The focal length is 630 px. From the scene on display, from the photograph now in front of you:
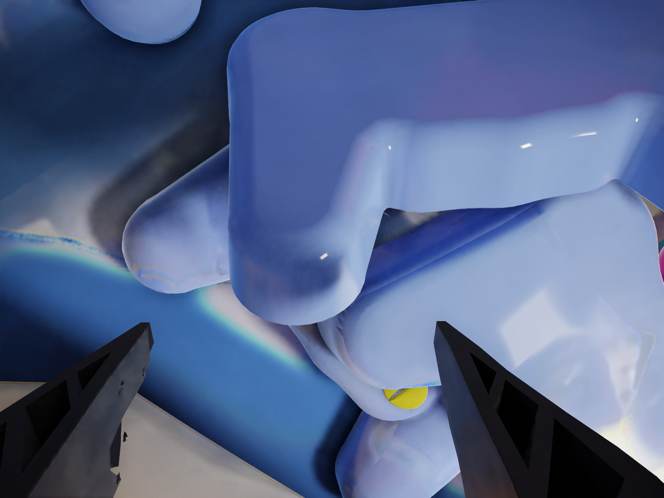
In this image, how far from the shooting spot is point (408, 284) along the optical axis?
14.3 cm

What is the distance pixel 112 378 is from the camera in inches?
3.33

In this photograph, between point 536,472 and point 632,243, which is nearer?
point 536,472

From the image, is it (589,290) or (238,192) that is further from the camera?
(589,290)

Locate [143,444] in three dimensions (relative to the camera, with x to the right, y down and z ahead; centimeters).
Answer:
(-3.9, 4.0, 12.8)

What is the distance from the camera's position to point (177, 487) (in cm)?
12.7

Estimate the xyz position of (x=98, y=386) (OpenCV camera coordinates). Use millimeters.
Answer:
(-30, 18, 81)

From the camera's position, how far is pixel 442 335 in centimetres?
9.6

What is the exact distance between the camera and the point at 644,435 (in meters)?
0.16

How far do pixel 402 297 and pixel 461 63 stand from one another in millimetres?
54

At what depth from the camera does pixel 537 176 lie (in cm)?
13.4

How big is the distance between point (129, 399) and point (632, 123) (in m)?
0.11

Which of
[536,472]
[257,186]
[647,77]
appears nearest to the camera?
[536,472]

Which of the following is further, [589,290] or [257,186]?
[589,290]

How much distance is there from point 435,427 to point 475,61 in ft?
0.33

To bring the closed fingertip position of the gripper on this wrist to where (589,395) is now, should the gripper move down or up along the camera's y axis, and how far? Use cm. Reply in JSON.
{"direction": "down", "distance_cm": 2.3}

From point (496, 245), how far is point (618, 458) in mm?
79

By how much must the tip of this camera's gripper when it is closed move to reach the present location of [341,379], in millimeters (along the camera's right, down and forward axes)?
(9, 22, 68)

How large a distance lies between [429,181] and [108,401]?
0.08m

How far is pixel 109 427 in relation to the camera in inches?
3.30

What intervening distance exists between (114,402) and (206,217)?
0.08 metres

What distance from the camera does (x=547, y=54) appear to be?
0.14 m

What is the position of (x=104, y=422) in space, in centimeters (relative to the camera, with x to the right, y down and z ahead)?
(-3.0, 2.3, 8.2)

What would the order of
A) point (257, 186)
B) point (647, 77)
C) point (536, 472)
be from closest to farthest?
point (536, 472)
point (257, 186)
point (647, 77)

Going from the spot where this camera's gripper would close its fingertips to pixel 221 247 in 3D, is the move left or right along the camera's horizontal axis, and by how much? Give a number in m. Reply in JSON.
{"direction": "left", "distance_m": 0.022}

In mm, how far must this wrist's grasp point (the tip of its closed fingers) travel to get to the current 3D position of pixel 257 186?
30

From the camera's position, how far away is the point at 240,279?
0.382ft
